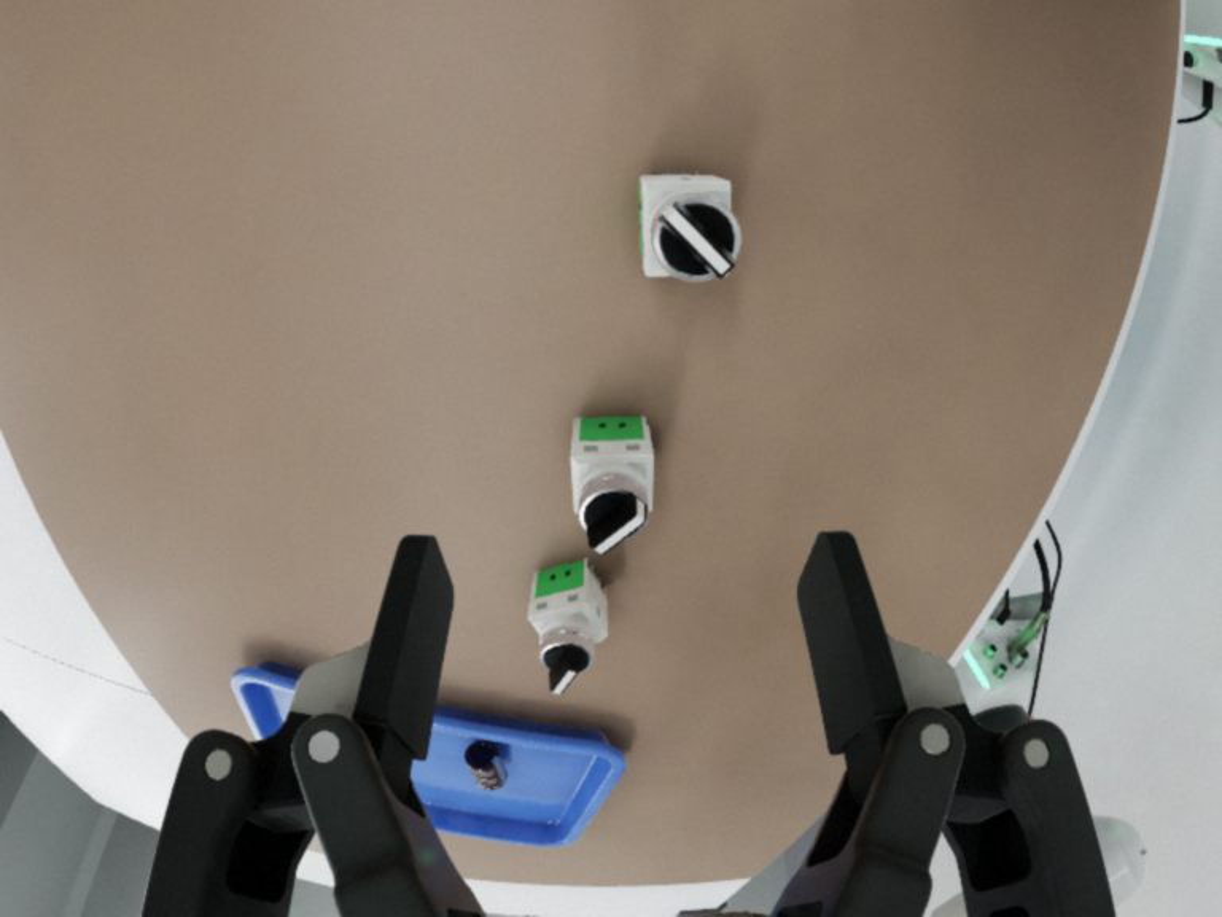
In the real world, how wide is the white switch seen at (621, 510), in inches? Answer in JSON. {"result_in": 1.3}
What depth would a depth sensor at the camera report for the white switch seen at (621, 510), in inches? Answer in JSON. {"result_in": 8.5}
Find the real distance, not the image one, between the small component seen at (492, 772) and the white switch seen at (621, 510). Report lengths in inches. Answer in JSON. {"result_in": 12.8}
